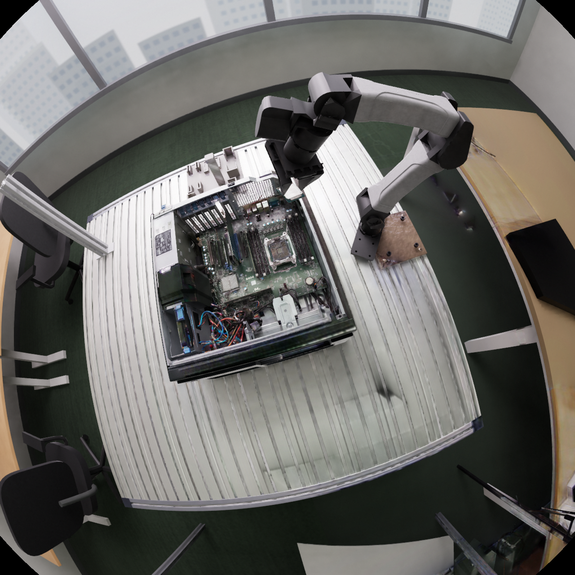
how far away is the point at (402, 369) from the flat black case near (550, 257)
[A] 1600 millimeters
[B] 822 millimeters
Answer: [B] 822 millimeters
Which is the far one, the flat black case near (550, 257) or the point at (440, 135)?
[A] the flat black case near (550, 257)
[B] the point at (440, 135)
Answer: [A] the flat black case near (550, 257)
What's the z-distance of the point at (139, 405) from the camera?
[A] 172 millimeters
[B] 668 millimeters
[C] 1316 millimeters
[D] 339 millimeters
Answer: [B] 668 millimeters
Is the open computer case near (227, 271) less than 300 millimeters away from where the picture was taken?
[A] Yes
[B] No
Answer: [B] No
The point at (111, 372) is how far from the camera?
[A] 238 millimeters
[B] 138 millimeters
[C] 411 millimeters
[D] 707 millimeters
Answer: [D] 707 millimeters
Give the depth of the point at (402, 369) relative to the camera.
[A] 622 millimeters
[B] 1183 millimeters
Answer: [A] 622 millimeters
Report the depth difference of the point at (525, 377) with respect to the point at (211, 443).
[A] 595 millimeters
[B] 1068 millimeters
Answer: [A] 595 millimeters
Give me the range from the camera to the point at (325, 321).
[A] 234 millimeters
[B] 510 millimeters
[C] 108 millimeters
Answer: [B] 510 millimeters
